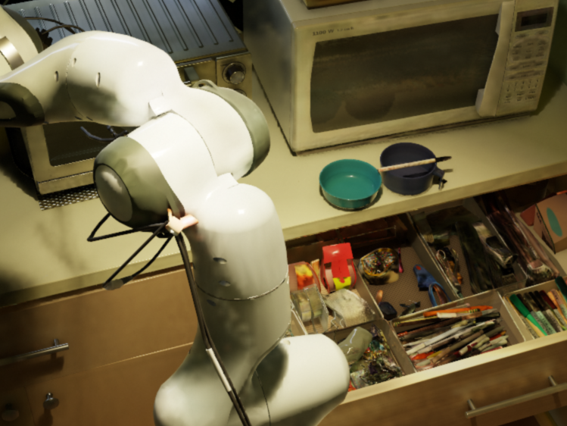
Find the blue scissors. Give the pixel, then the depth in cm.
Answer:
(425,277), 203.7 cm

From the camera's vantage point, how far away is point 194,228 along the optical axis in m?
1.143

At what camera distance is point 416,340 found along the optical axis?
1.932 m

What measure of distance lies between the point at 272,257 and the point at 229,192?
86 millimetres

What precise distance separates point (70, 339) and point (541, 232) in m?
0.959

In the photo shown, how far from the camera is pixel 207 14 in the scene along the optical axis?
6.405ft

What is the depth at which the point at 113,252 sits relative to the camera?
1841 mm

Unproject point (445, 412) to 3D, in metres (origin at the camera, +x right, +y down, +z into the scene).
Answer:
(0.279, 0.344, 1.776)

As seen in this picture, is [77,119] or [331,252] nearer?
[77,119]

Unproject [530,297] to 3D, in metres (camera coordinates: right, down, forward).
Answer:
(0.472, 0.161, 1.970)

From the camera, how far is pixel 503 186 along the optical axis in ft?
6.617

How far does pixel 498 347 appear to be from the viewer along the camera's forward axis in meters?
1.888

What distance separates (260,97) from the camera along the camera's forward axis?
2.185 m

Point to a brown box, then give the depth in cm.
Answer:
(557, 234), 206.6 cm

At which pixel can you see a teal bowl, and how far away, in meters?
(358, 186), 1.967 meters

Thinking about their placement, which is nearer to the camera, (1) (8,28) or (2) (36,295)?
(1) (8,28)

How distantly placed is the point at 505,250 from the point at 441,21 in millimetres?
466

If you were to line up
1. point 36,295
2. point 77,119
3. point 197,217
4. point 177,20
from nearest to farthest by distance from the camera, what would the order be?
point 197,217 < point 77,119 < point 36,295 < point 177,20

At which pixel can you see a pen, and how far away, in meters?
(481,312), 1.943 meters

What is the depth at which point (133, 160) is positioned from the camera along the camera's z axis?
110.3 cm

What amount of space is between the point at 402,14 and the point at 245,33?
19.07 inches

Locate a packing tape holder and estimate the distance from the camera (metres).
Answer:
(344, 258), 1.993 metres
